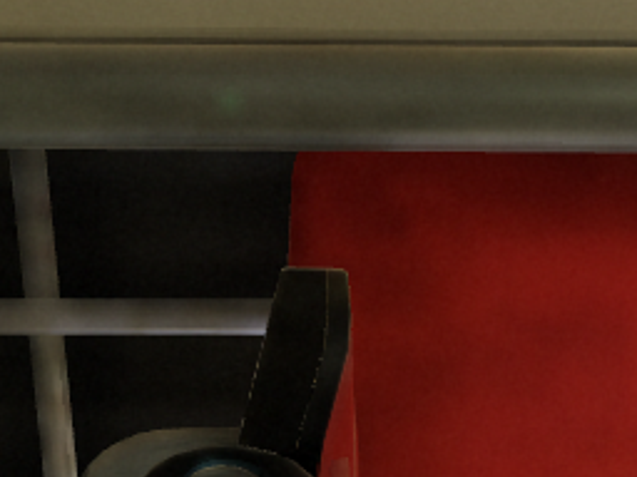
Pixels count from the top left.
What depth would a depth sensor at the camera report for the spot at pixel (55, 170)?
9.2 inches
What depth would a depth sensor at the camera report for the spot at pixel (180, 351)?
9.5 inches
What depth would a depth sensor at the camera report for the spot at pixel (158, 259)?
9.4 inches
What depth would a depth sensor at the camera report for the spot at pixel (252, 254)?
9.3 inches
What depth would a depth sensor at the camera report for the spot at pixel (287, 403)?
5.3 inches
